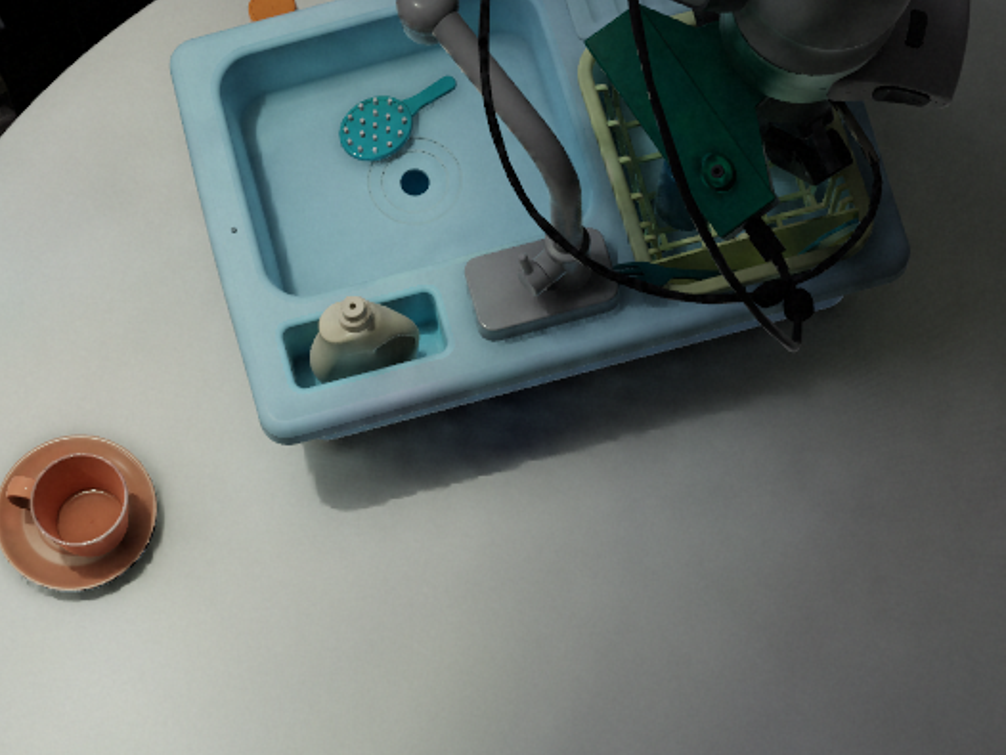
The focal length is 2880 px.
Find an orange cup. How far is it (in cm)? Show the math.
Location: (96, 520)
Opposite edges: (46, 468), (122, 540)
Size in pixels = √((122 − 46)² + (540 − 468)²) = 105 px
True size ≈ 6.3 cm
Depth = focal length × true size ÷ size in pixels = 2880 × 6.3 ÷ 105 = 172.8 cm
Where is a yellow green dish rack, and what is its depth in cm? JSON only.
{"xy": [616, 176], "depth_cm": 169.5}
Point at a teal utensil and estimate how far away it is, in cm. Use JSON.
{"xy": [371, 134], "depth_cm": 178.5}
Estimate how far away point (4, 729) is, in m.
1.715
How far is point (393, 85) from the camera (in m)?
1.802
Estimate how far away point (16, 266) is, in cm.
182.4
